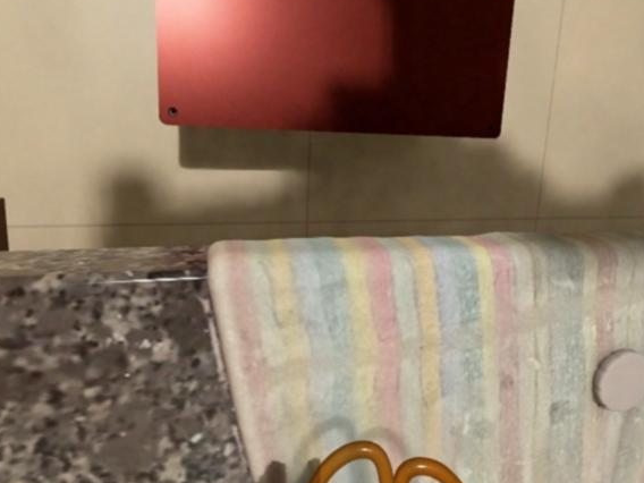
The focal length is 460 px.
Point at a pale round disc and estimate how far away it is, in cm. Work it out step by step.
Position in the image: (621, 380)
Opposite edges: (605, 408), (638, 351)
Span in pixels = sqrt((638 - 605)^2 + (408 - 351)^2) = 66 px
Actual span ≈ 3.1 cm
Depth = focal length * actual span / span in pixels = 460 * 3.1 / 66 = 21.6 cm
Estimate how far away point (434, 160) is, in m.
1.064
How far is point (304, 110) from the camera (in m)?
0.706
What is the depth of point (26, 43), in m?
0.806
